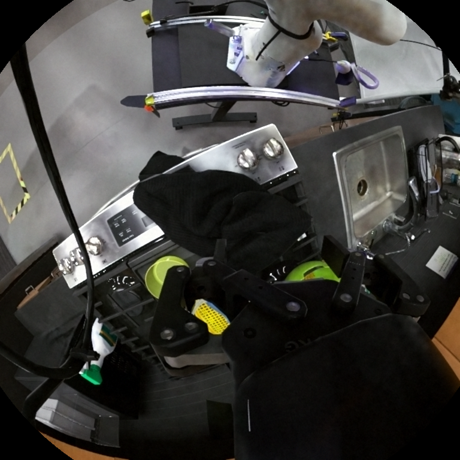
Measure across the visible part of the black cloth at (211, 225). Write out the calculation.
True span ≈ 21.3 cm
Edges: (197, 255), (238, 173)
Apparent span = √((238 − 197)² + (255 − 173)²) = 92 px
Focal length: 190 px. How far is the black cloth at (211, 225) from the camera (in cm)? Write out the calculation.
Distance = focal length × true span ÷ apparent span = 190 × 21.3 ÷ 92 = 44.0 cm
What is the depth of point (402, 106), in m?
0.602
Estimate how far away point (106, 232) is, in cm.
42.7
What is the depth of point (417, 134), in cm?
59.5
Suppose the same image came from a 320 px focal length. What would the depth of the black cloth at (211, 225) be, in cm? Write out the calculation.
Distance = focal length × true span ÷ apparent span = 320 × 21.3 ÷ 92 = 74.1 cm
